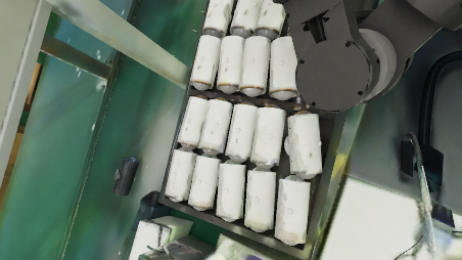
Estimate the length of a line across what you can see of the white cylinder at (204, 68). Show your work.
Real span ≈ 11.8 cm
Edge pixels: (200, 89), (213, 34)
Apparent span = √((213 − 200)² + (89 − 34)²) = 57 px
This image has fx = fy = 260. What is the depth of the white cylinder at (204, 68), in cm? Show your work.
Distance from the camera = focal length × real span ÷ apparent span = 260 × 11.8 ÷ 57 = 53.8 cm
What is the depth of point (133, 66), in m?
0.82
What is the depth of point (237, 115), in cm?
50.0
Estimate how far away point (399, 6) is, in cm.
21.8
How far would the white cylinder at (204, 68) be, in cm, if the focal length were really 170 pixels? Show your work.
Distance from the camera = focal length × real span ÷ apparent span = 170 × 11.8 ÷ 57 = 35.2 cm
